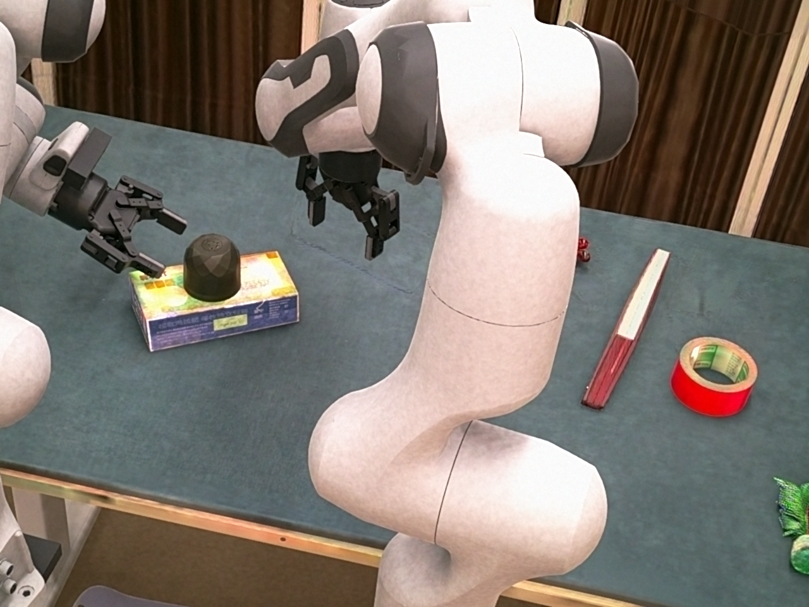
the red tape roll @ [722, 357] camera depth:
1.7 metres
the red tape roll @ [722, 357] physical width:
0.1 metres
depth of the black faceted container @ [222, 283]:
1.7 metres
